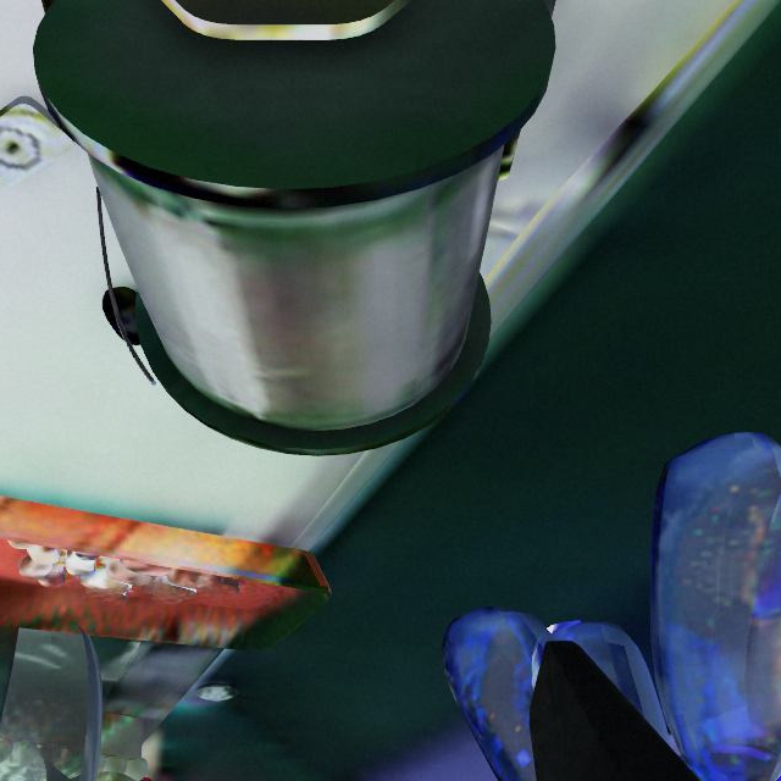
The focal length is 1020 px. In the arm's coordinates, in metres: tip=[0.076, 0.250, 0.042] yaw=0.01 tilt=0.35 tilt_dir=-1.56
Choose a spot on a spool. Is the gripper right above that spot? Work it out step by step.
Spool: pixel (276, 276)
Where the gripper would land: (169, 275)
Offset right in the image ≈ 0.016 m
Offset up in the image ≈ 0.008 m
Image right, in the arm's axes = (cos(yaw), sin(yaw)) = (cos(0.01), sin(0.01)) = (1.000, 0.010)
Image up, in the arm's axes = (-sin(yaw), cos(yaw)) = (-0.010, 1.000)
Move = offset right × image right + offset up × image up = 0.016 × (1.000, 0.010) + 0.008 × (-0.010, 1.000) = (0.016, 0.008) m
Goal = tip + move = (0.076, 0.250) + (0.016, 0.008) = (0.092, 0.258) m
Distance to move = √(0.016² + 0.008²) = 0.018 m
Lined up (within 0.02 m)? 0.018 < 0.02, so yes
